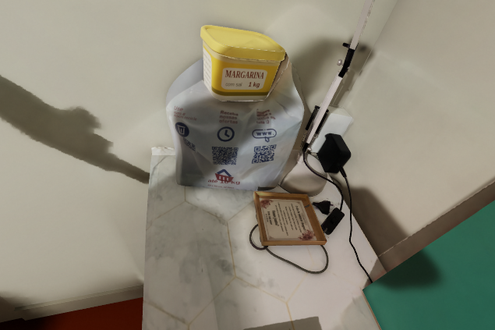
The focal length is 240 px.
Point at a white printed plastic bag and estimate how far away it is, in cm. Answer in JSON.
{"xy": [200, 126], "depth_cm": 37.8}
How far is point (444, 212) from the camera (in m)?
0.391
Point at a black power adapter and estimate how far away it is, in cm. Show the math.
Location: (337, 154)
Edge pixels: (330, 173), (337, 134)
Apparent size = √((337 − 330)² + (173 − 134)²) = 40 px
Actual size ≈ 10.1 cm
Depth = focal length × actual size ÷ apparent size = 240 × 10.1 ÷ 40 = 60.6 cm
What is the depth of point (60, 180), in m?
0.541
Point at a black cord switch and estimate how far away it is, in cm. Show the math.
Location: (330, 223)
Edge pixels: (313, 202), (336, 225)
Apparent size = √((336 − 313)² + (225 − 202)²) = 33 px
Actual size ≈ 7.3 cm
Depth = focal length × actual size ÷ apparent size = 240 × 7.3 ÷ 33 = 53.1 cm
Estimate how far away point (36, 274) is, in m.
0.749
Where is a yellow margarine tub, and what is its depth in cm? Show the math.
Location: (254, 82)
Edge pixels: (203, 68), (271, 86)
Apparent size = √((271 − 203)² + (86 − 68)²) = 70 px
Actual size ≈ 12.0 cm
Depth = focal length × actual size ÷ apparent size = 240 × 12.0 ÷ 70 = 41.1 cm
